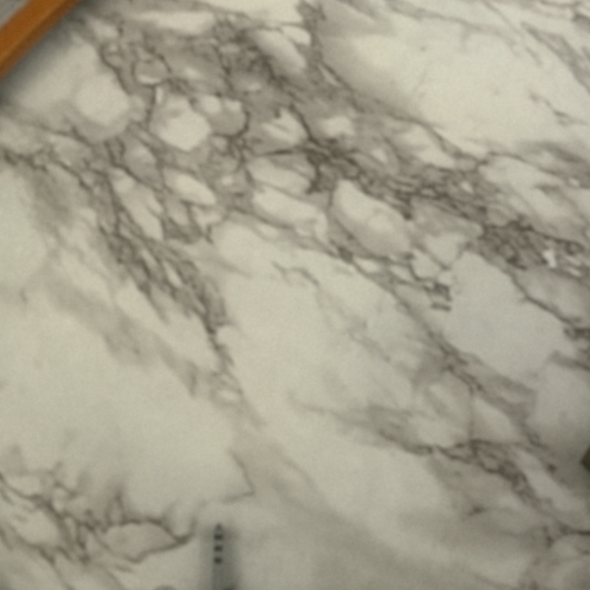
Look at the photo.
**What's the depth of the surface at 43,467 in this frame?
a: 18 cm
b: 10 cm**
a

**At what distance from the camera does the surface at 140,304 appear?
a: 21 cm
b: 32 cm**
a

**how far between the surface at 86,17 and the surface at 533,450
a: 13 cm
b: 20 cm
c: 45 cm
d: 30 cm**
d

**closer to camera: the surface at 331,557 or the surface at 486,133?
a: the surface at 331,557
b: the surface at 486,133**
a

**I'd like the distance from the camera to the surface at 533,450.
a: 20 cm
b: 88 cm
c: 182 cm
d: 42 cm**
a

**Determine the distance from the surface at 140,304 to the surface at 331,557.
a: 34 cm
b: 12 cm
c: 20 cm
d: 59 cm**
b

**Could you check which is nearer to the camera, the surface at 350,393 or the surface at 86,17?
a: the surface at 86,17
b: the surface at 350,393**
b

